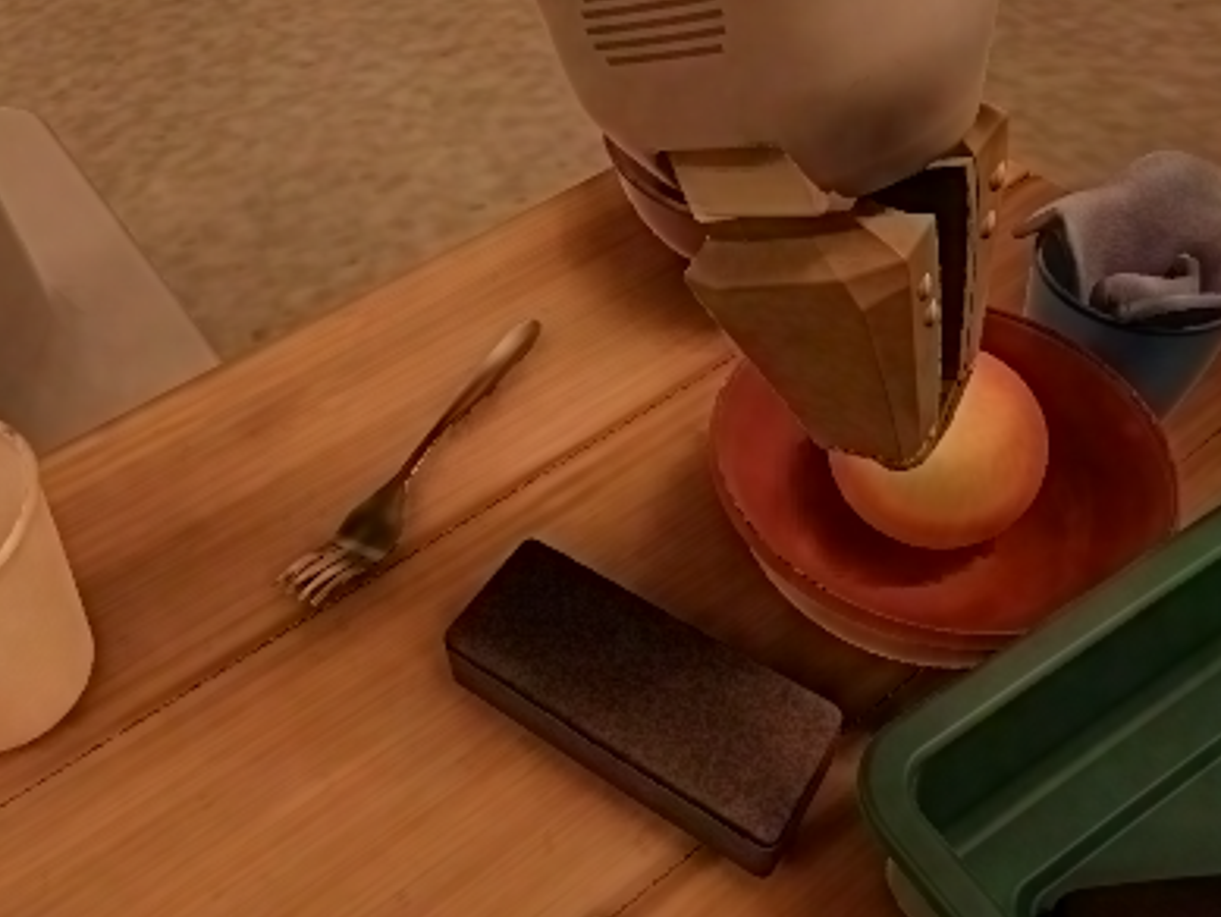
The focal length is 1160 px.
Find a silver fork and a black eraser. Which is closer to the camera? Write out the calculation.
Silver fork: pixel (384, 522), depth ~ 45.5 cm
Black eraser: pixel (632, 708), depth ~ 36.4 cm
Compare the depths: 36.4 < 45.5
Answer: black eraser
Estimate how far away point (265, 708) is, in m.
0.408
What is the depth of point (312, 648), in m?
0.423
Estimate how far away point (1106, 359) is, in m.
0.406
